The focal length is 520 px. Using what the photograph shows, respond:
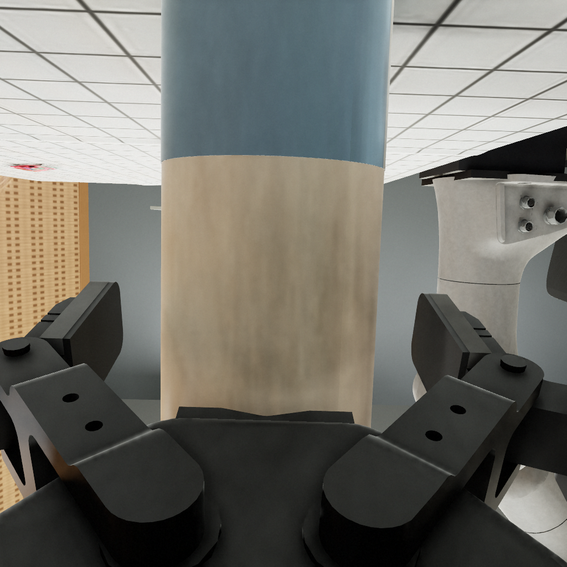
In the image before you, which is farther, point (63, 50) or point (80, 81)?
point (80, 81)

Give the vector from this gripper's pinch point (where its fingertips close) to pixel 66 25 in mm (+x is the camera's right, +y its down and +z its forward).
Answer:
(-72, -98, 26)

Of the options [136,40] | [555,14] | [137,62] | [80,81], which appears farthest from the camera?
[80,81]

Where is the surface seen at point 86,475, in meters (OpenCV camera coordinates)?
(-0.024, 0.023, 0.064)

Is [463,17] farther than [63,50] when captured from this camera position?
No

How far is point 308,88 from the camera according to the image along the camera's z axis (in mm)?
120

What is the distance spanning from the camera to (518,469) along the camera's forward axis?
0.112 m

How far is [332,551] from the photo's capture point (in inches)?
2.46

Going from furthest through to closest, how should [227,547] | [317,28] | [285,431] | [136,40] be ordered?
[136,40]
[317,28]
[285,431]
[227,547]

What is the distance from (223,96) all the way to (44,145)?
47.2 centimetres

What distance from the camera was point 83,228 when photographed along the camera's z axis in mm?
1584

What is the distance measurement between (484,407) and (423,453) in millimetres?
18

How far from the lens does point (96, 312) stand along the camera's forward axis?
12.9 centimetres

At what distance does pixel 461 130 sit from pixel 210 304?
0.298 metres

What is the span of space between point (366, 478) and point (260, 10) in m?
0.101

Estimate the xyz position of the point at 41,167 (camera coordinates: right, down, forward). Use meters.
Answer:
(-0.335, -0.161, 0.726)

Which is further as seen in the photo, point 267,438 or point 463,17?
point 463,17

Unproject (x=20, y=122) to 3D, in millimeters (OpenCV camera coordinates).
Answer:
(-196, -120, 391)

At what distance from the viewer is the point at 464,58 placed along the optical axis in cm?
20.8

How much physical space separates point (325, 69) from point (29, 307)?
1509 mm

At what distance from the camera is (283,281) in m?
0.125

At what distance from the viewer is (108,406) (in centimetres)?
8.1

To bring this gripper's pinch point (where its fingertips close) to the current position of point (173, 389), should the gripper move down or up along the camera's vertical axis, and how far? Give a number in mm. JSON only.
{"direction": "down", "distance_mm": 20}

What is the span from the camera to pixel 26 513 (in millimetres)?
69

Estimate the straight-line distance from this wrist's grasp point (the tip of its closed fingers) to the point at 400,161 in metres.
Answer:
0.446

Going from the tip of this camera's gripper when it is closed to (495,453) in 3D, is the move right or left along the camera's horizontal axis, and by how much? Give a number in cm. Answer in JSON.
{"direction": "right", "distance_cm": 4.0}

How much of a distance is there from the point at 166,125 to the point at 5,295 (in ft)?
4.701
